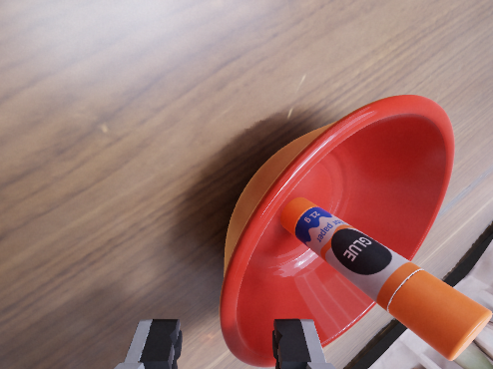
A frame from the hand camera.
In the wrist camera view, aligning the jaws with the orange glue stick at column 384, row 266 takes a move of 7.2 cm to the right and 1.2 cm up.
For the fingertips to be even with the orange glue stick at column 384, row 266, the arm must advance 2.0 cm.
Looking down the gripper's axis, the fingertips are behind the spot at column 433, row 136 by 6.2 cm.
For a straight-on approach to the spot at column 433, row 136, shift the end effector 10.5 cm to the right and 6.2 cm up.
